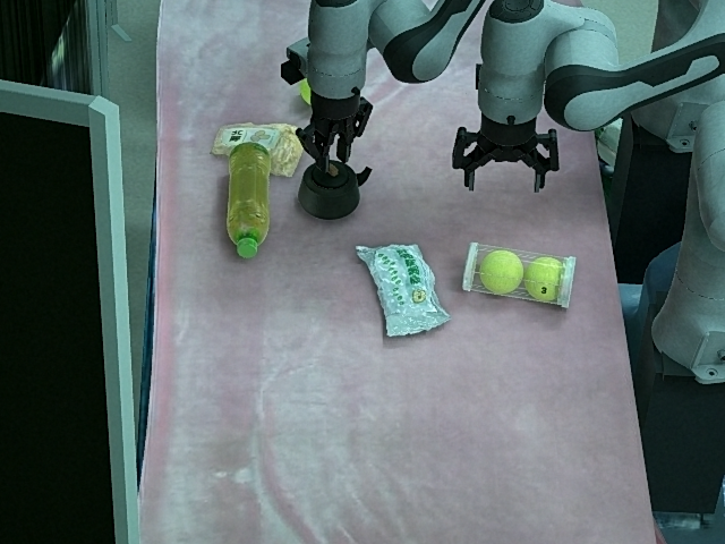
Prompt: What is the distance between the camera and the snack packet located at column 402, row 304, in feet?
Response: Along the camera's viewing axis, the snack packet located at column 402, row 304 is 10.7 feet out.

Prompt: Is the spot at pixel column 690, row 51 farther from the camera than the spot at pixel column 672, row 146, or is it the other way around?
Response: Checking the spot at pixel column 690, row 51 against the spot at pixel column 672, row 146, the farther from the camera turns out to be the spot at pixel column 672, row 146.

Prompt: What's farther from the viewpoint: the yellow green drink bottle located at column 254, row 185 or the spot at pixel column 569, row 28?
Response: Between the yellow green drink bottle located at column 254, row 185 and the spot at pixel column 569, row 28, the object deeper in the scene is the yellow green drink bottle located at column 254, row 185.

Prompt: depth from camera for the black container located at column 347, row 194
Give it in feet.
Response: Relative to the camera, the black container located at column 347, row 194 sits at a depth of 11.1 feet.

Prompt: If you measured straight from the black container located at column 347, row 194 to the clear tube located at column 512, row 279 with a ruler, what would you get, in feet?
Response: The actual distance between the black container located at column 347, row 194 and the clear tube located at column 512, row 279 is close to 1.0 feet.

